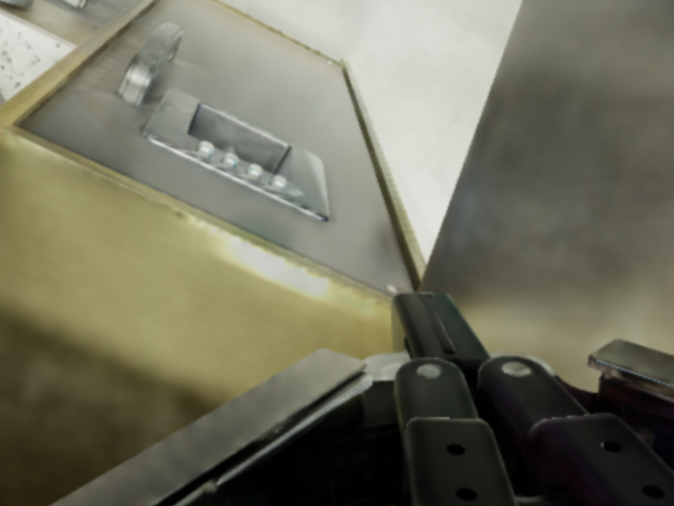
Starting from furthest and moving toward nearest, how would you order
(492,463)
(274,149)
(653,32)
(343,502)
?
(274,149)
(653,32)
(343,502)
(492,463)

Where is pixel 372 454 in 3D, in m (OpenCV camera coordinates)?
(0.006, 0.033, 0.119)

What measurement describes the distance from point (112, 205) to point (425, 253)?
0.92 meters

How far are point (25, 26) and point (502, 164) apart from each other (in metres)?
0.37

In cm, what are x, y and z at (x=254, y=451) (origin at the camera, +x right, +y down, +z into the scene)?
(-1.2, 2.8, 10.1)

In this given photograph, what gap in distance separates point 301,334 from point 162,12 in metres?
0.51

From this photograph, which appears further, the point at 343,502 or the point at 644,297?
the point at 644,297

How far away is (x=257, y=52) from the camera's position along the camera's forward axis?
84.3 centimetres

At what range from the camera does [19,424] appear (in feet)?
1.43

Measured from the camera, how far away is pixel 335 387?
4.48 inches

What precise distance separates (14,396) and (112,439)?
65 mm

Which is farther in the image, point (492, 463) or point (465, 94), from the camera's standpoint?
point (465, 94)

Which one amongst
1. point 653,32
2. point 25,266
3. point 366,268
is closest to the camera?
point 653,32

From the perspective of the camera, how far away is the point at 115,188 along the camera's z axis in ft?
1.22

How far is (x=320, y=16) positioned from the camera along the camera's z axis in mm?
1060

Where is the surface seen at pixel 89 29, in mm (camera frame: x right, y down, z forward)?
(-206, -186, 582)

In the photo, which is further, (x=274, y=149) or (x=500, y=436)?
(x=274, y=149)

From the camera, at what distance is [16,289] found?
393 millimetres

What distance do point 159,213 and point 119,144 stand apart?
0.245 feet

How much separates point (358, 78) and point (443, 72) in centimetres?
13.1

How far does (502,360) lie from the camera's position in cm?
13.0

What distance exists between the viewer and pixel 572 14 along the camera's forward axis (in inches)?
11.16

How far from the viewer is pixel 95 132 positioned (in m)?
0.42
